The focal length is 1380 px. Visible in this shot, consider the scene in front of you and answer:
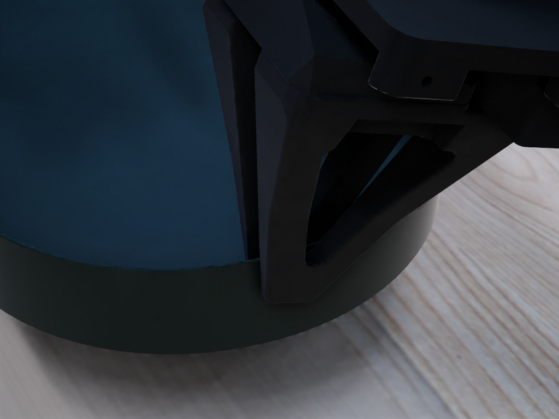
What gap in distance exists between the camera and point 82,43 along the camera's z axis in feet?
1.570

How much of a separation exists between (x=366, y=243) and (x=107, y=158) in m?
0.112

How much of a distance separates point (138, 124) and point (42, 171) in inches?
1.44

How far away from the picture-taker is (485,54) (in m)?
0.272

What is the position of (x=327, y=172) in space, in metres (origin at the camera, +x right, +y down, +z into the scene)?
(0.012, -0.010, 0.358)

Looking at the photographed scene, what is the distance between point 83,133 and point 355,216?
12.6cm

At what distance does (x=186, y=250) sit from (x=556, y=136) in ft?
0.423

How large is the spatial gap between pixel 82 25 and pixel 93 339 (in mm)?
157

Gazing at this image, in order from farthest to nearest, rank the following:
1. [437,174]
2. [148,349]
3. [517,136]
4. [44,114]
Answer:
[44,114]
[148,349]
[437,174]
[517,136]

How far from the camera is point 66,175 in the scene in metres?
0.422

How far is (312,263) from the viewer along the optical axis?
349 mm

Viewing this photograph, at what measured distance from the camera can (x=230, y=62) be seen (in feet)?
1.056

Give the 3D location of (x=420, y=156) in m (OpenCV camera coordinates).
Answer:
(0.034, -0.013, 0.336)

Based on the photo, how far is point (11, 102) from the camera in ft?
1.483

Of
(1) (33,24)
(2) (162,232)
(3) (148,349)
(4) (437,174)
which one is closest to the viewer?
(4) (437,174)

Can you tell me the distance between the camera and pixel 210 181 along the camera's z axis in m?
0.419

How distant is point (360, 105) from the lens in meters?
0.298

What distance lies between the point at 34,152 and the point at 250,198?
0.111 m

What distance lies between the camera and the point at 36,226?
404 mm

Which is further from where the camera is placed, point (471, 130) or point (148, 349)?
point (148, 349)

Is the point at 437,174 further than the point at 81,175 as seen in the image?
No

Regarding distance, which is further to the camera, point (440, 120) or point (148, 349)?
point (148, 349)

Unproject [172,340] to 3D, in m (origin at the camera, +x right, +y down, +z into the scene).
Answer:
(-0.028, 0.034, 0.363)
